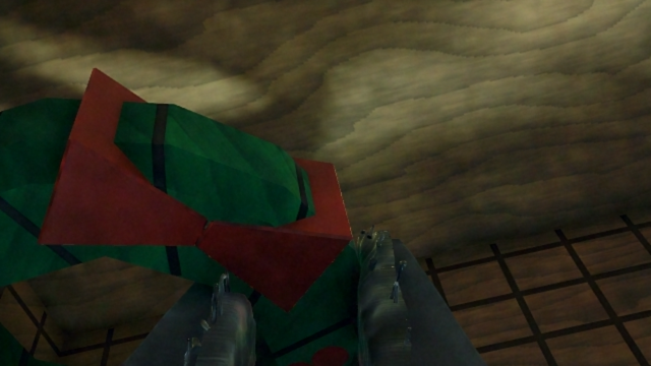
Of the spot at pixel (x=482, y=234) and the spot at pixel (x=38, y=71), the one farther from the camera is the spot at pixel (x=482, y=234).
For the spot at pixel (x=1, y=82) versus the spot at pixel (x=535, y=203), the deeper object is the spot at pixel (x=535, y=203).
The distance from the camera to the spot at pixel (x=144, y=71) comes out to 11.2 centimetres.
